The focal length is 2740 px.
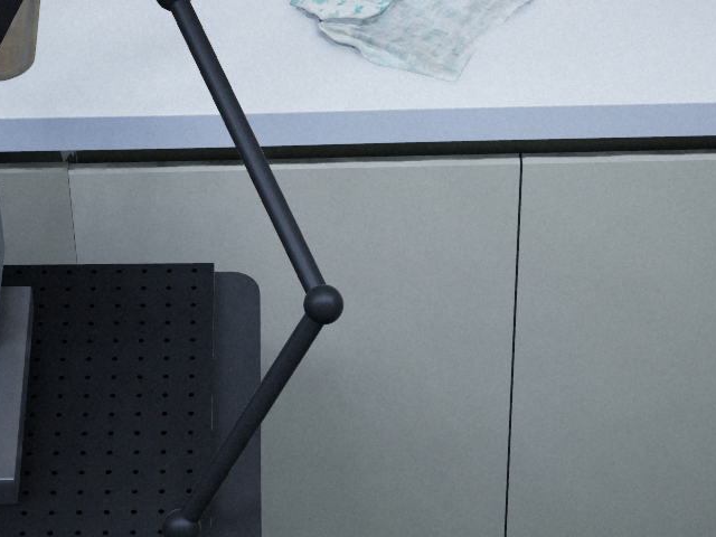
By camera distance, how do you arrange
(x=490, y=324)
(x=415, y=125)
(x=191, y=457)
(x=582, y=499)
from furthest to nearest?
(x=582, y=499)
(x=490, y=324)
(x=415, y=125)
(x=191, y=457)

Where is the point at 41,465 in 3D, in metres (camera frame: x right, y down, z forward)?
(-0.293, 0.183, 2.547)

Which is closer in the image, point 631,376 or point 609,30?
point 609,30

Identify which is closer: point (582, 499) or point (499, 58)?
point (499, 58)

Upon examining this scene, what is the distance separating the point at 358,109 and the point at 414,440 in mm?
490

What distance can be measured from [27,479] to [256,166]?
0.370 metres

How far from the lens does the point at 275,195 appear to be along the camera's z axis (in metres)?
2.430

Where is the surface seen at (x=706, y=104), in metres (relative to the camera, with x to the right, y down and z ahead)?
(0.348, -0.164, 2.745)

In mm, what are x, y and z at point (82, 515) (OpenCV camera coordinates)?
(-252, 225, 2502)

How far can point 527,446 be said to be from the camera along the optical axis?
3.085m

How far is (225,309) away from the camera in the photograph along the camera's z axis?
2725 mm

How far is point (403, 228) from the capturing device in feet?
9.383

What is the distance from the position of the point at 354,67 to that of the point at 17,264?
1.367 feet

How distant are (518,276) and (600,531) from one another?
418 mm

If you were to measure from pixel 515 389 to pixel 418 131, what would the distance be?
0.395 metres

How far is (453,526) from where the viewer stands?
3.171 meters

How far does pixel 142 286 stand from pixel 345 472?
0.477 meters

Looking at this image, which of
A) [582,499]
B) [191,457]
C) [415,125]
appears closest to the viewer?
[191,457]

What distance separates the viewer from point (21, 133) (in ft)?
9.010

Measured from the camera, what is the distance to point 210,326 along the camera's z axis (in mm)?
2688

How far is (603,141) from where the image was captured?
9.240 ft

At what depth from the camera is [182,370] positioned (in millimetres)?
2642

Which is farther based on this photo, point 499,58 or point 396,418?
point 396,418
